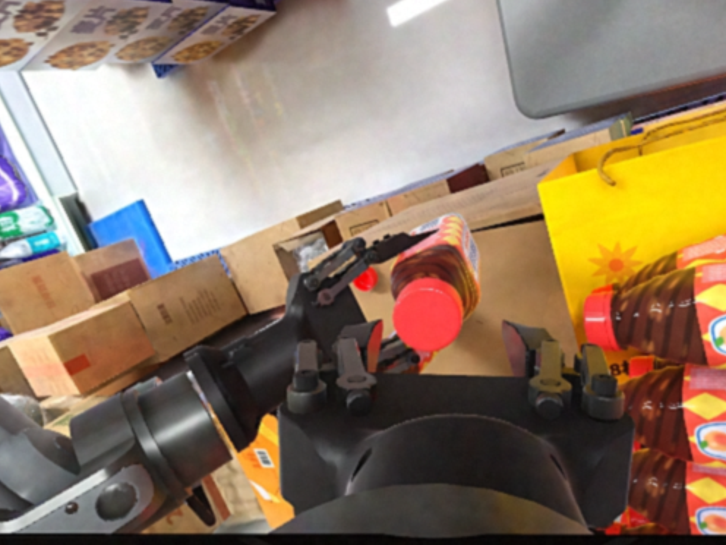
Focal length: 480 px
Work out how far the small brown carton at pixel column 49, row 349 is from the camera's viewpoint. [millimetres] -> about 1311 millimetres
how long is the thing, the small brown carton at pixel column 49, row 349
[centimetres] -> about 36.2 centimetres
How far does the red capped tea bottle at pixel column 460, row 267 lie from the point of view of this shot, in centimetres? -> about 30.4 centimetres
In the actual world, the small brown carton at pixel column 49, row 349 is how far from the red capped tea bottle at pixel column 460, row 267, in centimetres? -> about 145.6 centimetres
